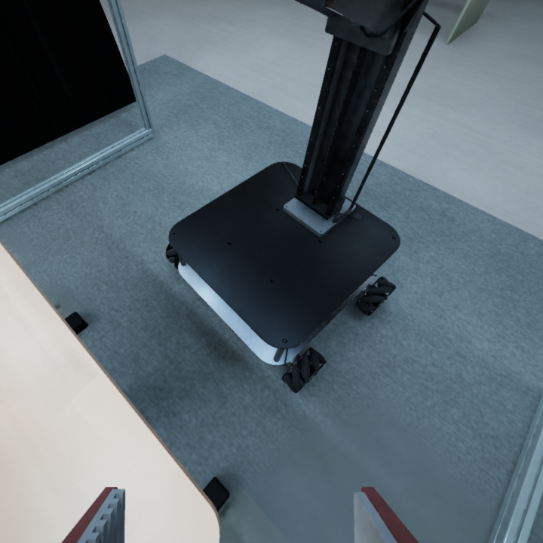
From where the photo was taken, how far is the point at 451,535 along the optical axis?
79.3 cm

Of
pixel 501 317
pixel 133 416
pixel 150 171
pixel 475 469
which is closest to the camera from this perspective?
pixel 133 416

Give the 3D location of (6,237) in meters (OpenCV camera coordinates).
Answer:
(-1.223, -0.153, 1.129)

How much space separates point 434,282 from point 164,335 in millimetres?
1122

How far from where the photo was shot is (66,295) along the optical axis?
1018 mm

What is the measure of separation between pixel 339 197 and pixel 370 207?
687 millimetres

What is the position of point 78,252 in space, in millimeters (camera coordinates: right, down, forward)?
(-870, -84, 1133)

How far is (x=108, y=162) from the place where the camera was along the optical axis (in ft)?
4.813

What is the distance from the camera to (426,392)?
100.1cm

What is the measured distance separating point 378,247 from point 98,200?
1293 millimetres

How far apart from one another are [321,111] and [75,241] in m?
1.131

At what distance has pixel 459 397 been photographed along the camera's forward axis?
1.006 meters

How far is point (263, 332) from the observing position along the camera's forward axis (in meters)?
0.726

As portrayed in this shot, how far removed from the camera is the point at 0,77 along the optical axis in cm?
116.7

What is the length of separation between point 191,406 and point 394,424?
663mm

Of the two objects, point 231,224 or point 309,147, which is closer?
point 309,147

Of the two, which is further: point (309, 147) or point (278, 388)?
point (278, 388)

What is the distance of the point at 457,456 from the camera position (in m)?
0.904

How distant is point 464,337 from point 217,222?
1008mm

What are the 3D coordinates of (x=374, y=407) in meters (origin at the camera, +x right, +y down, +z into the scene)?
(0.326, 0.455, 0.949)

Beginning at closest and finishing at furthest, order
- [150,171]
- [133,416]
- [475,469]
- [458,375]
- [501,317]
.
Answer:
[133,416], [475,469], [458,375], [501,317], [150,171]

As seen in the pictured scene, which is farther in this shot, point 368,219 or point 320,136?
point 368,219

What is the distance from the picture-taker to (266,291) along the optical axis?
795 mm
